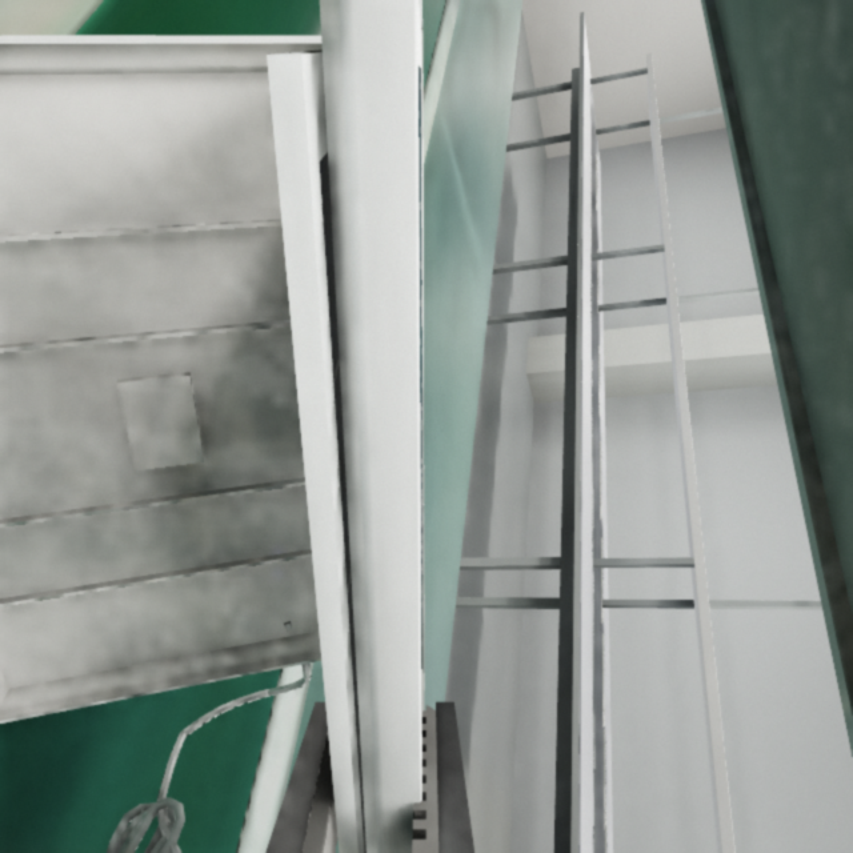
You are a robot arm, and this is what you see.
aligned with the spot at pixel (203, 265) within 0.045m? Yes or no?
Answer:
no
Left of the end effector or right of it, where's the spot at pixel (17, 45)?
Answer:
left
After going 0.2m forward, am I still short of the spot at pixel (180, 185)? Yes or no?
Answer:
no
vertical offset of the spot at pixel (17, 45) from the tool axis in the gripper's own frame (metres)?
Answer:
up by 0.142
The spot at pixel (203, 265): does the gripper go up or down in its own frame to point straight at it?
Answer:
up
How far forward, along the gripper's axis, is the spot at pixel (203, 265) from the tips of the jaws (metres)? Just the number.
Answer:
0.102
